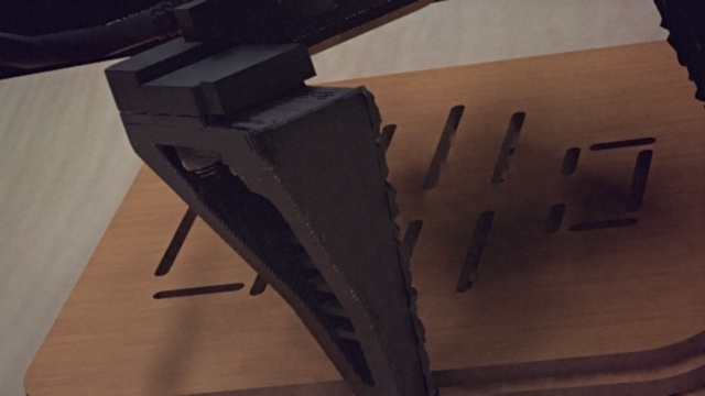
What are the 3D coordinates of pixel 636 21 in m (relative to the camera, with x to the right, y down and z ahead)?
(0.069, -0.043, 0.685)

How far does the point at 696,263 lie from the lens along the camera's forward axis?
0.54m

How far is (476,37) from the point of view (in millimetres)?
698

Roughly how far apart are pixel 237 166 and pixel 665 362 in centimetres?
9.1

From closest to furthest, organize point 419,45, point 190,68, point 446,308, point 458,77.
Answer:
point 190,68 → point 446,308 → point 458,77 → point 419,45

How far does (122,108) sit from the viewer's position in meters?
0.52

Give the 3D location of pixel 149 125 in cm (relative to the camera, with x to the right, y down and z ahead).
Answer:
(-3.7, -1.3, 51.1)

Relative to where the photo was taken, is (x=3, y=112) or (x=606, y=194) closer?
(x=606, y=194)

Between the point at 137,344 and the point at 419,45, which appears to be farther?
the point at 419,45

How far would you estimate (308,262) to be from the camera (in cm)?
51.4

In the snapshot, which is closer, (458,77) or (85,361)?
(85,361)

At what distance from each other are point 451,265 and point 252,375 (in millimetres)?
49

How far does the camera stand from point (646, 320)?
52.4cm

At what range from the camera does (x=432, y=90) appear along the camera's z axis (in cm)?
64.2

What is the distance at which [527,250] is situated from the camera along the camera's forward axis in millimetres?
561

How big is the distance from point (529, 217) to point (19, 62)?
10.8cm

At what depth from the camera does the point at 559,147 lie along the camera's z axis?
600mm

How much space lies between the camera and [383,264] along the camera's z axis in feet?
1.61

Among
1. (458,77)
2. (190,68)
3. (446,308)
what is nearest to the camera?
(190,68)

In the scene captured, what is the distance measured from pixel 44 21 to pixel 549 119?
3.713 ft

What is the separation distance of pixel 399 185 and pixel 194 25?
0.351 feet

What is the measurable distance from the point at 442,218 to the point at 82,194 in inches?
4.65

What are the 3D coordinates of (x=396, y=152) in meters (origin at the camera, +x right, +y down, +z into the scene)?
(0.010, -0.010, 0.616)
